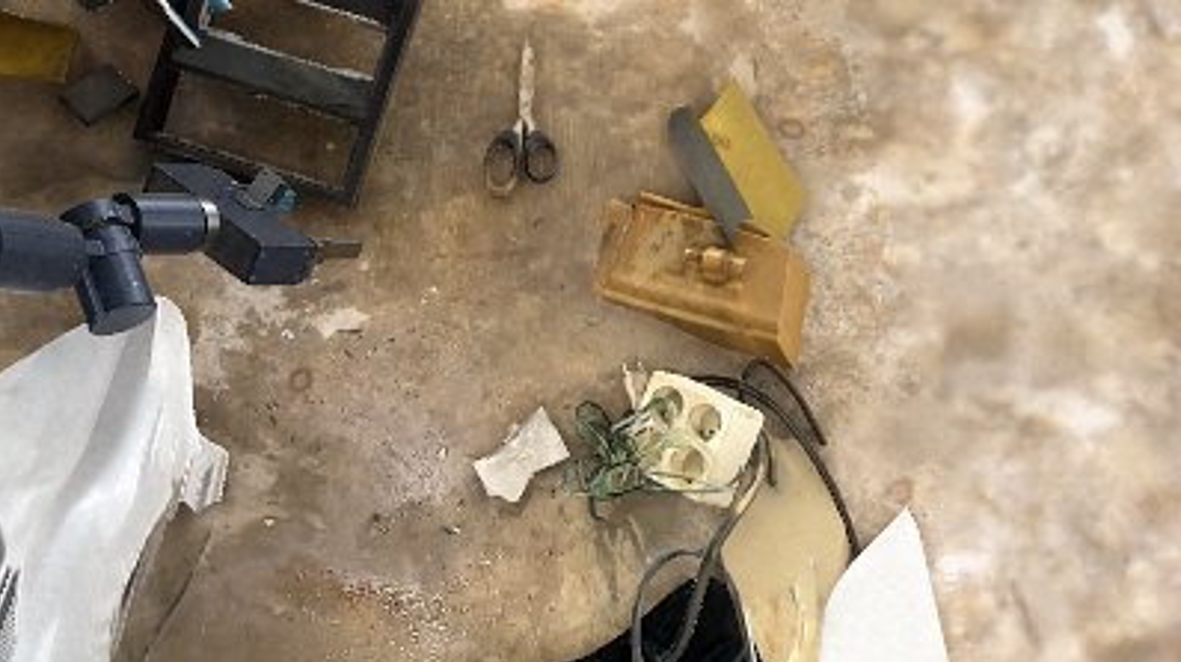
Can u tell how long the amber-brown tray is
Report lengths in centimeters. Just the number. 21
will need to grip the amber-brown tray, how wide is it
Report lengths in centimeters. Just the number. 11
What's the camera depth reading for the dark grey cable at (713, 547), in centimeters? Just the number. 434
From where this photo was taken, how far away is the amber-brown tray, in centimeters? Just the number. 457
